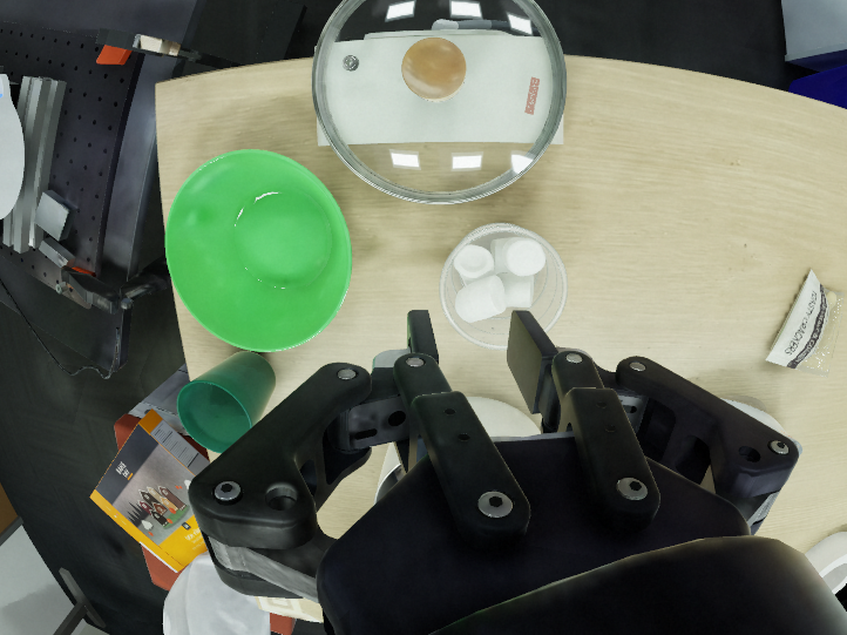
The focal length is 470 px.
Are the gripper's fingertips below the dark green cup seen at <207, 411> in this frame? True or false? False
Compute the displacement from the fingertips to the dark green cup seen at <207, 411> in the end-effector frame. Left 202 mm / down 176 mm / forward 193 mm
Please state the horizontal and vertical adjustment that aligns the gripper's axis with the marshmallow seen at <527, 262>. Right 67 mm / down 17 mm
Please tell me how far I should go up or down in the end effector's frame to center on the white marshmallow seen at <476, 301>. Down 50 mm
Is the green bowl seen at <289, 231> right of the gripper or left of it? Left
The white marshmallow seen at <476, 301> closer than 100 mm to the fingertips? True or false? False
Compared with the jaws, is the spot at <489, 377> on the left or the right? Right
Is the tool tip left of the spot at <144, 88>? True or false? False
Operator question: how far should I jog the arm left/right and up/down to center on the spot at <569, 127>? Right 115 mm / up 77 mm
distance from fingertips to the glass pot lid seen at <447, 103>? Roughly 163 mm
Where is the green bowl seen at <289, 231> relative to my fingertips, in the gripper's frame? Left 114 mm / down 16 mm / forward 235 mm
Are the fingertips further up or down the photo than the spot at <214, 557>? Up
